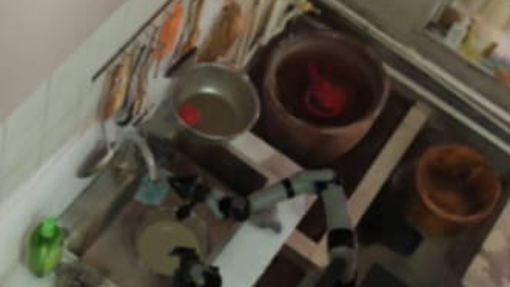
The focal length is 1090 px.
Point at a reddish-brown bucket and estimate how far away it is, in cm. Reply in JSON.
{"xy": [359, 74], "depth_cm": 451.8}
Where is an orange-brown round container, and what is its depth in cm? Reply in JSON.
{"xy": [456, 173], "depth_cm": 460.3}
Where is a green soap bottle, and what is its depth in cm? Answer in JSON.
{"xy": [46, 250], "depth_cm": 301.8}
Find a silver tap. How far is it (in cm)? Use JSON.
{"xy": [120, 161], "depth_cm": 333.6}
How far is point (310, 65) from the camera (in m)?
4.50
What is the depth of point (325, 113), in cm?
438.6
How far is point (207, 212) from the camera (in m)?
3.64
